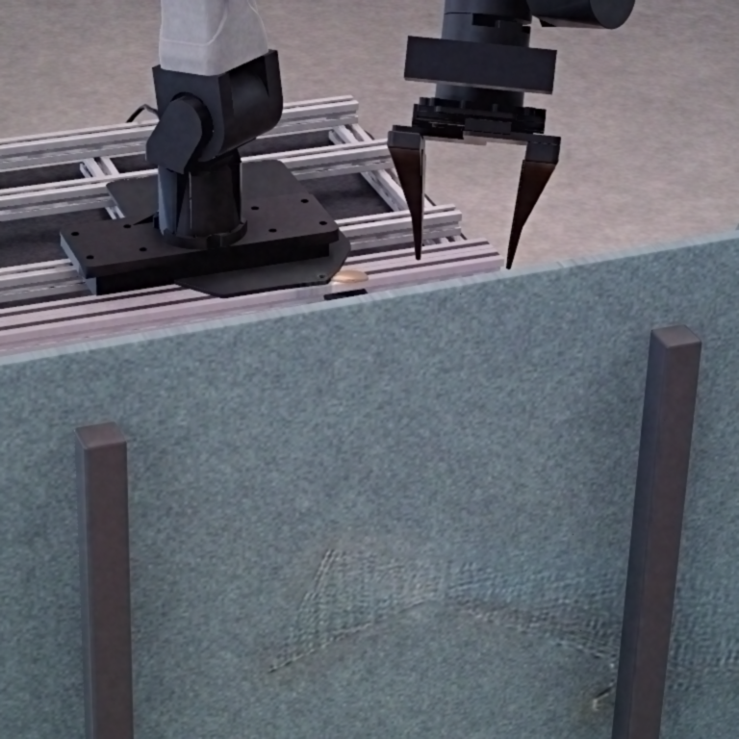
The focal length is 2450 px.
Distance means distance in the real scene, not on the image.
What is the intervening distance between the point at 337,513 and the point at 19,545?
0.167 m

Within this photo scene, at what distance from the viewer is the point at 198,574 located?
1.244 m

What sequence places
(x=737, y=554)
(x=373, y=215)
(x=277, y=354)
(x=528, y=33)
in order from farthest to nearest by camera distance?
1. (x=373, y=215)
2. (x=528, y=33)
3. (x=737, y=554)
4. (x=277, y=354)

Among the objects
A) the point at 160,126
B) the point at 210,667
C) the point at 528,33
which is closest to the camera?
the point at 210,667

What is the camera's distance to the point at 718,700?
4.683 ft

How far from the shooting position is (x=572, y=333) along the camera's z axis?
4.134 feet

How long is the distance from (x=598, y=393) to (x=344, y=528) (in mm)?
152

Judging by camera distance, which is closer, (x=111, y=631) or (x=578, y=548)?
(x=111, y=631)

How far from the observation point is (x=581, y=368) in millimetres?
1273

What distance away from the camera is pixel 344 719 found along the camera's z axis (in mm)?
1327

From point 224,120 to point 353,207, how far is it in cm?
30.8

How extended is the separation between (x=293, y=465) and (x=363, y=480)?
0.136 feet

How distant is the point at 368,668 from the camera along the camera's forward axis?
1.316m

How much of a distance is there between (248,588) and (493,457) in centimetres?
14.4

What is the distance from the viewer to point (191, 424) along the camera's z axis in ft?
3.935

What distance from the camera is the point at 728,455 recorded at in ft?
4.396

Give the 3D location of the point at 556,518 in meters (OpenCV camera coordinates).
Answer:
(0.100, 0.080, 1.315)

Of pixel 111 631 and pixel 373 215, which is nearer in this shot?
pixel 111 631

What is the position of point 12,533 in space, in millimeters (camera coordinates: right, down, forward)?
(-173, 80, 1190)

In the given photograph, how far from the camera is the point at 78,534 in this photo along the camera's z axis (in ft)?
3.939

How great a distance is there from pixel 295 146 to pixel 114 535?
96.6cm

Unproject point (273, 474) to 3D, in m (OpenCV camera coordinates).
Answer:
(-0.048, 0.053, 1.232)

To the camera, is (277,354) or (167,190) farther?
(167,190)
